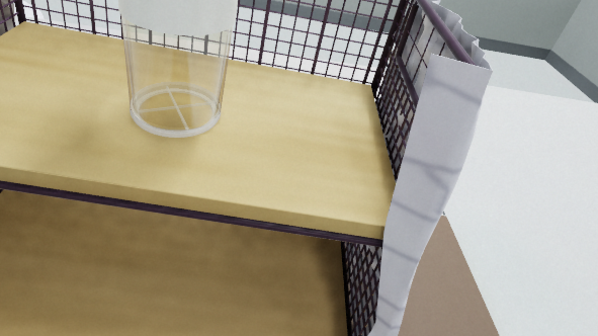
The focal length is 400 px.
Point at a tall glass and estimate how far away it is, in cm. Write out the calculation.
Pixel: (180, 86)
Edges: (121, 19), (235, 19)
Size in the image = 235 - 121 = 114 px
Real size: about 5.8 cm
Depth = focal length * real size / size in the image = 400 * 5.8 / 114 = 20.4 cm
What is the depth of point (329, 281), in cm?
32.3
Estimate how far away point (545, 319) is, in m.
0.354
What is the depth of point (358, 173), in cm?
24.7
